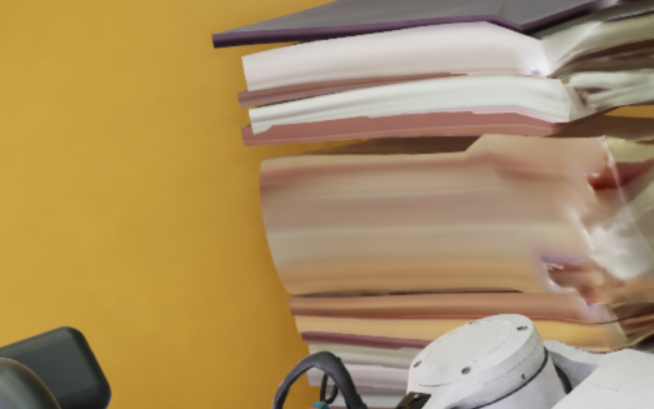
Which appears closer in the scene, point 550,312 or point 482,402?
point 482,402

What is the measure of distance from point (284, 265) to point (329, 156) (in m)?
0.10

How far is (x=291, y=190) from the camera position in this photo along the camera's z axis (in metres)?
2.47

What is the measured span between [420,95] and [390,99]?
30mm

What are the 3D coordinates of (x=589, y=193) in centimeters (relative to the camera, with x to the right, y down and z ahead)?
(15.7, -0.7, 225.0)

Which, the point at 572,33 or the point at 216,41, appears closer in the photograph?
the point at 572,33

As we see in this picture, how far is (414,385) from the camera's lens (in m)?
2.06

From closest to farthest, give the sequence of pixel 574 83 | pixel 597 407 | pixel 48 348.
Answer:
1. pixel 48 348
2. pixel 597 407
3. pixel 574 83

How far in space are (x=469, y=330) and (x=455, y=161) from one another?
0.893ft

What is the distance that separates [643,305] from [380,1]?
0.33m

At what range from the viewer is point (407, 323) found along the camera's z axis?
7.925ft

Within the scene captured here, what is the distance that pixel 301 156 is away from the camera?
2.46m

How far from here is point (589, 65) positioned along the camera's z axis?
2.33 m

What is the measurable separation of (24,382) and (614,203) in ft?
2.43

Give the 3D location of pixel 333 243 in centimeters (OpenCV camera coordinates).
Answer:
(0.4, 2.5, 245.5)

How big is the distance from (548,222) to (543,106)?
0.241ft

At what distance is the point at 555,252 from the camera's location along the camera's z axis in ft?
7.50

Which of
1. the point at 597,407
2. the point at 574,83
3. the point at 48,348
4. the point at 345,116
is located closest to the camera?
the point at 48,348

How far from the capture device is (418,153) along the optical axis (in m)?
2.37

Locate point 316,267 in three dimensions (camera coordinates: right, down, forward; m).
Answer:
(-0.007, 0.041, 2.476)

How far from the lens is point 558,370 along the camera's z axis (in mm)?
2091

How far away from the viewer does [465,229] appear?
7.698 ft

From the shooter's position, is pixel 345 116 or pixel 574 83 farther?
pixel 345 116
